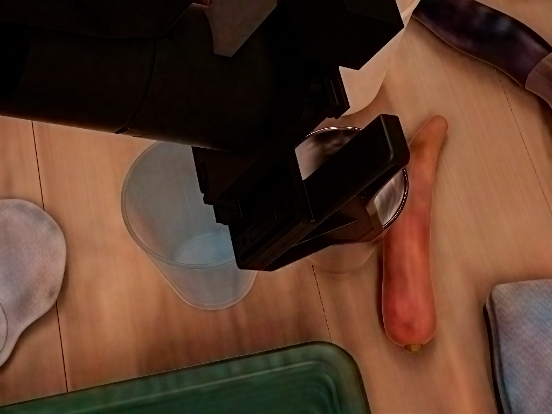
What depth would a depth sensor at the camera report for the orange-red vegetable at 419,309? 53 cm
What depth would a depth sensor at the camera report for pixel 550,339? 53 cm
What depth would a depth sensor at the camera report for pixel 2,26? 34 cm
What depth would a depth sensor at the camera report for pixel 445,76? 63 cm
